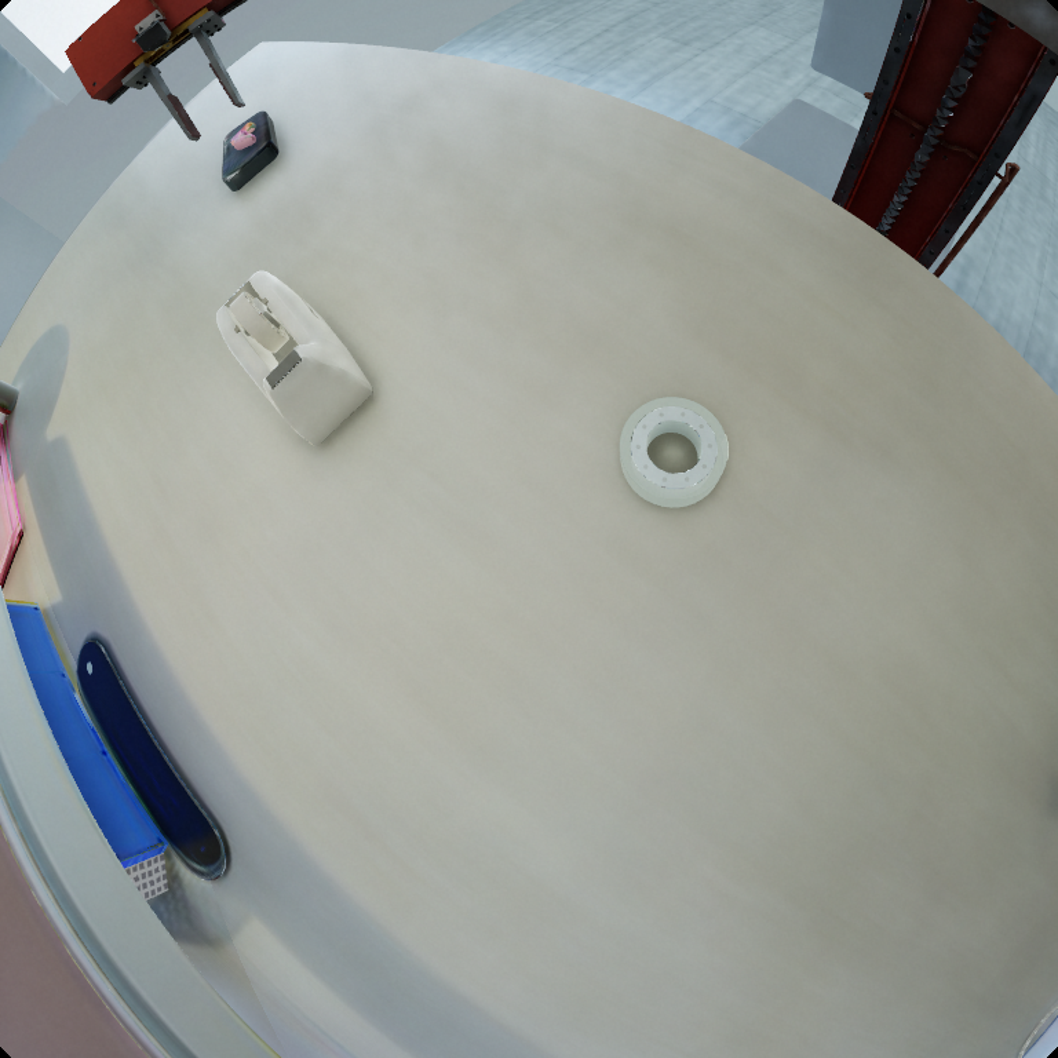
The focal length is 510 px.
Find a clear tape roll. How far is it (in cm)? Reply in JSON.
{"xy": [642, 469], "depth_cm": 22.3}
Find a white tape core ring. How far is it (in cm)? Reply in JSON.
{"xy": [270, 334], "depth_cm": 24.5}
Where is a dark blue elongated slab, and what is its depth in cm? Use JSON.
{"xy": [181, 809], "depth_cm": 25.1}
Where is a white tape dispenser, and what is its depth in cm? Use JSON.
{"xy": [317, 365], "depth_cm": 23.0}
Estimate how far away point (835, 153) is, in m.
0.643
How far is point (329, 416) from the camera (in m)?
0.261
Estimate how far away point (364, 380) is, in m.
0.265
